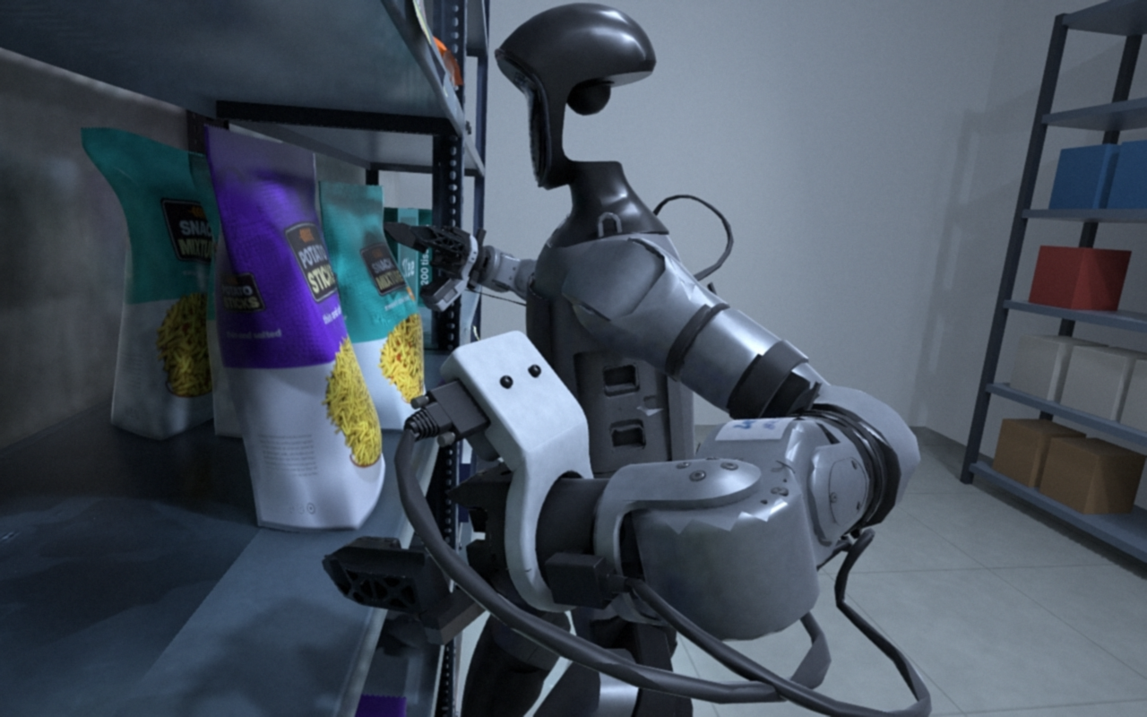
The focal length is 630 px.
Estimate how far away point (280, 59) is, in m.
0.657
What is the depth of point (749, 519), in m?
0.203
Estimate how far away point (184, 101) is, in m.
0.866
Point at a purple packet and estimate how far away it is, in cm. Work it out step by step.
Position in the image: (268, 267)
Edge pixels: (242, 134), (332, 532)
Size in pixels = √((332 − 242)² + (532 − 134)²) = 408 px
Real size ≈ 27.7 cm
Depth = focal length × real size / size in pixels = 630 × 27.7 / 408 = 42.8 cm
